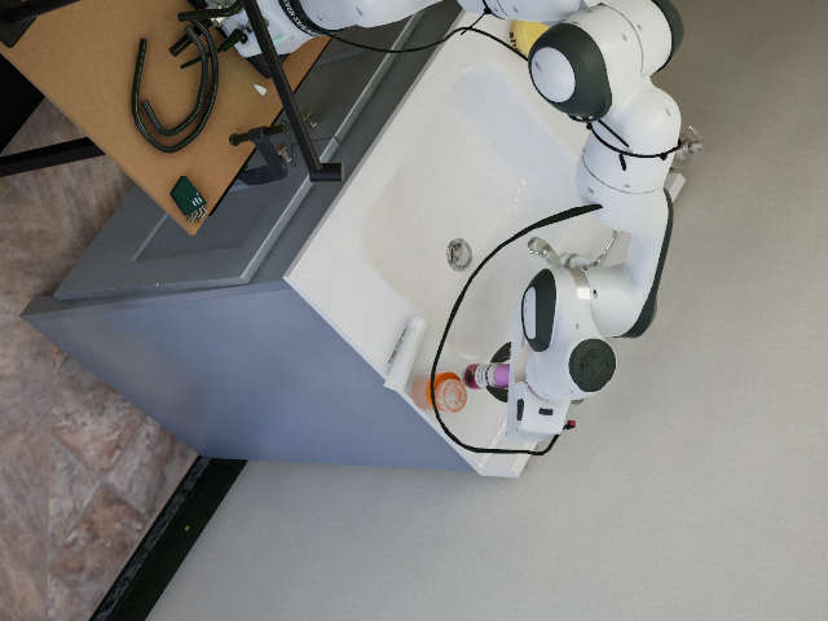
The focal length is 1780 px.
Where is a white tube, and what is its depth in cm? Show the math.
Pixel: (397, 371)
Opposite edges: (391, 389), (413, 328)
Apparent size = √((413 − 391)² + (389 − 328)²) = 65 px
True size ≈ 9.6 cm
Distance from the camera = focal length × true size ÷ apparent size = 1780 × 9.6 ÷ 65 = 262.9 cm
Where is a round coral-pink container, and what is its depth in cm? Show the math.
Pixel: (445, 393)
Opposite edges: (450, 379), (450, 412)
Apparent size = 412 − 379 = 33 px
True size ≈ 4.9 cm
Distance from the camera = focal length × true size ÷ apparent size = 1780 × 4.9 ÷ 33 = 264.3 cm
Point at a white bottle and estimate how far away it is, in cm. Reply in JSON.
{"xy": [481, 371], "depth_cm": 266.2}
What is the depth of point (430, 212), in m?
2.90
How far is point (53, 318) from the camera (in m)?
3.15
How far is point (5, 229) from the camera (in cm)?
321.1
